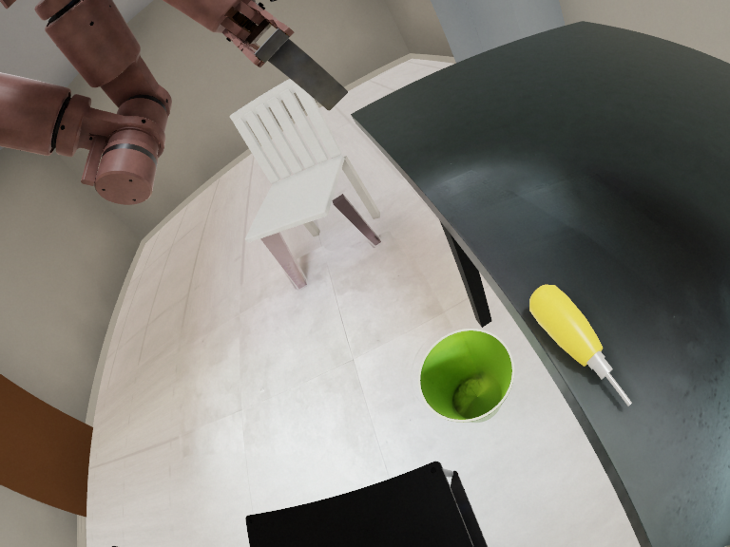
How much distance separates the camera from the chair near (285, 199) (millimetres)?
Answer:
1402mm
Next, the distance between pixel (286, 59) and the green waste bin near (467, 358). Report lengths in millimetres.
Answer:
927mm
How far does pixel (302, 185) sit from the chair near (285, 199) (millimetres)?
Answer:
103mm
Between pixel (393, 530) and the green waste bin near (467, 358), which is further from where the shot was taken?
Answer:
The green waste bin near (467, 358)
Using depth, how far is pixel (117, 66) from pixel (261, 163) (millimetres)?
Answer:
1418mm
Is pixel (261, 163) less than 700mm out from the lens?
Answer:
No
how about pixel (585, 347), is it farther than 100mm from the camera
Answer:
Yes
